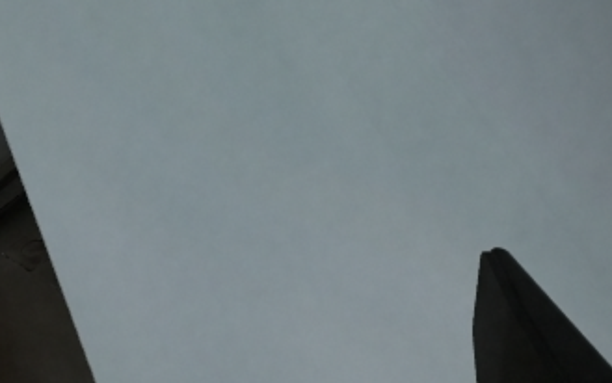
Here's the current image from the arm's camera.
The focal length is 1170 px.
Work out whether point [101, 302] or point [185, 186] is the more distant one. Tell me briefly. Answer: It would be point [101, 302].
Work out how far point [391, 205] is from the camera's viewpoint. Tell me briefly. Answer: Estimated at 36.3 centimeters.
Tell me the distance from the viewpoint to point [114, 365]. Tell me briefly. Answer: About 58.1 centimeters.
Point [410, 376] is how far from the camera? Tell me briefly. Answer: 40.4 centimeters.
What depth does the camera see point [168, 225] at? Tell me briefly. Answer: The camera is 46.8 centimeters from point [168, 225].
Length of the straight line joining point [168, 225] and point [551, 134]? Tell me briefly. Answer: Around 20.4 centimeters, point to point.
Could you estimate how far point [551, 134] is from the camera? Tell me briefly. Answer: It's 30.5 centimeters away.
